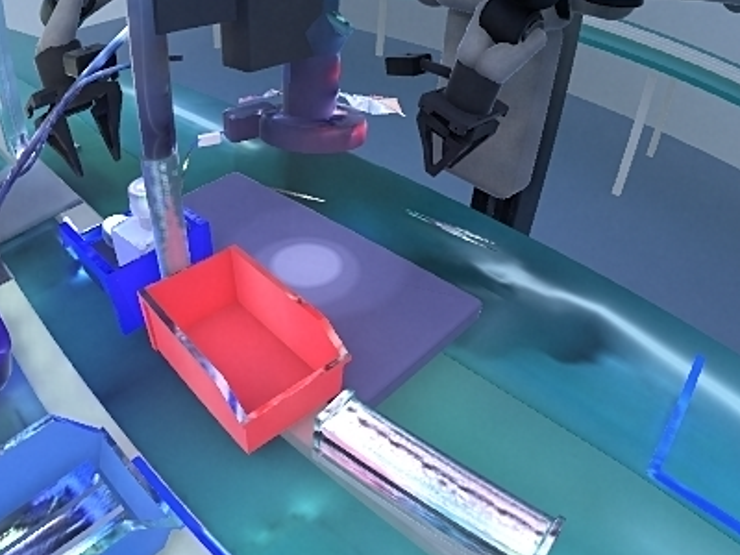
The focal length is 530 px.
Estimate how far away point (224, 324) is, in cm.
50.4
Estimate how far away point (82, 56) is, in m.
0.407
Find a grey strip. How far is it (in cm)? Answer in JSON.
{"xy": [369, 474], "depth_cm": 35.8}
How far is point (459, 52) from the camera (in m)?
0.511
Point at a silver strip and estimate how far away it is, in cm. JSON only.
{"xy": [531, 535], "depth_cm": 30.6}
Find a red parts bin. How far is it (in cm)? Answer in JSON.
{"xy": [283, 365], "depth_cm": 46.9}
